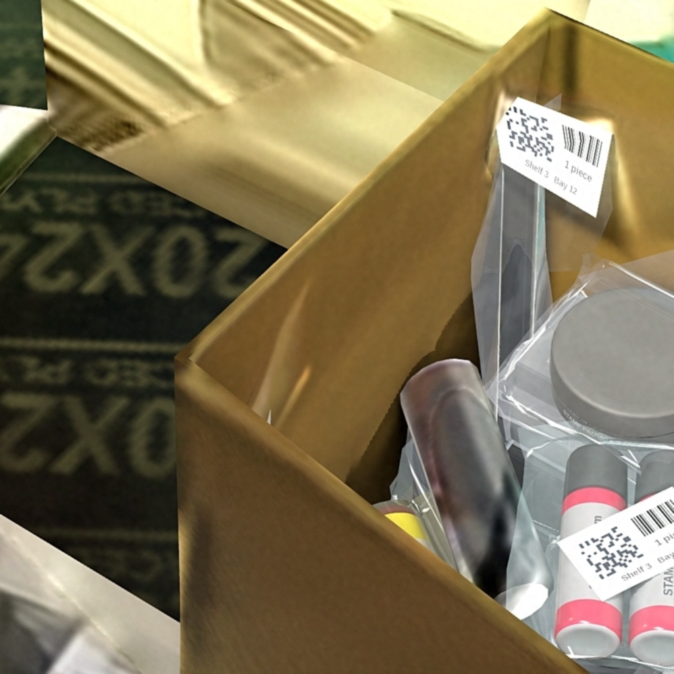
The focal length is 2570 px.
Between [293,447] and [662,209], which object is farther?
[662,209]

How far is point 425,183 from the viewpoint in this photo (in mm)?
847

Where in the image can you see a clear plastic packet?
[531,235]

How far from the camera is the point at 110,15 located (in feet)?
3.46

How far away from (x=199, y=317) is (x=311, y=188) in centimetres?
7.1

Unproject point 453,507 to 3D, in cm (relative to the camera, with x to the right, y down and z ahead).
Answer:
(4.0, 5.9, 89.1)

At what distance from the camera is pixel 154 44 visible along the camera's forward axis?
41.39 inches

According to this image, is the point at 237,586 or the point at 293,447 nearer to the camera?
the point at 293,447

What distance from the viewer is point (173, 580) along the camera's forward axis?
0.98m

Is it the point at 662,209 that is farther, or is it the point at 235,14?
the point at 235,14

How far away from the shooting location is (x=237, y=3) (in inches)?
39.65

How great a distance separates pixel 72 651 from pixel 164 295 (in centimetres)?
18.7

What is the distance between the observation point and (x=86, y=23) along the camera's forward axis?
106.9 cm

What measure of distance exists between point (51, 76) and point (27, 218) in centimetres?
6.2

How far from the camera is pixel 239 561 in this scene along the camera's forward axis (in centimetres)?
82.3

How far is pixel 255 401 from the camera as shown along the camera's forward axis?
2.696 ft

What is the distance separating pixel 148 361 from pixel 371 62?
0.16 meters

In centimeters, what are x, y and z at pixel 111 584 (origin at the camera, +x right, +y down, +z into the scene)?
(-8.5, 9.3, 96.6)
